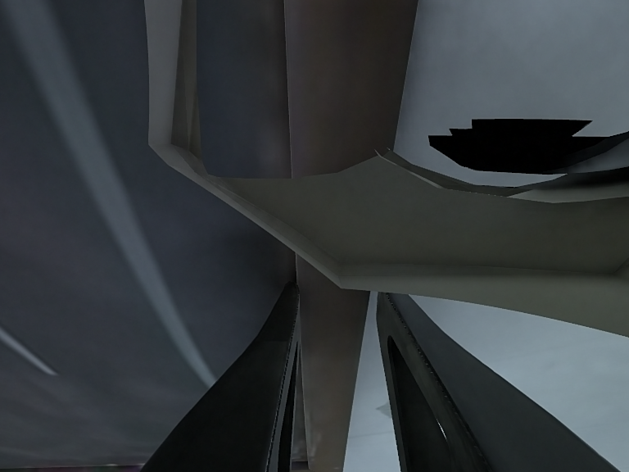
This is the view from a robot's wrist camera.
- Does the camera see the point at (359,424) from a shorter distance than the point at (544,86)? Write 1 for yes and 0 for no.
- 0
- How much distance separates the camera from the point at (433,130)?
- I'd estimate 93 mm.
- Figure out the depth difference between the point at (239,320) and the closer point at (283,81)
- I'd say 54 mm.
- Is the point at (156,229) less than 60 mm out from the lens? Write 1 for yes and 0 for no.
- 0
